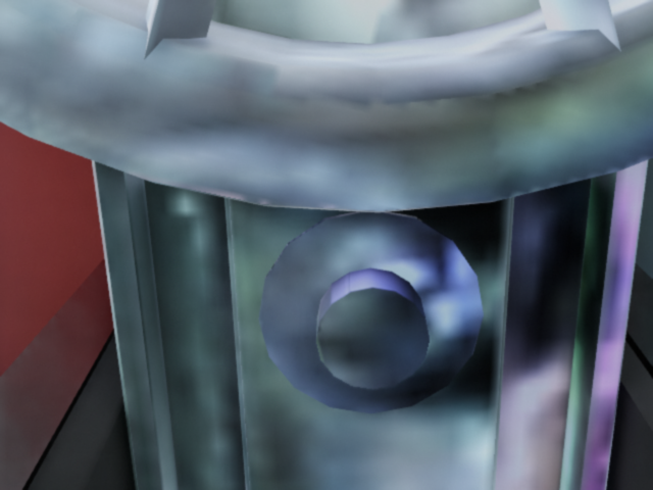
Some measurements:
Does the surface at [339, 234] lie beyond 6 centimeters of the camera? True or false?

false

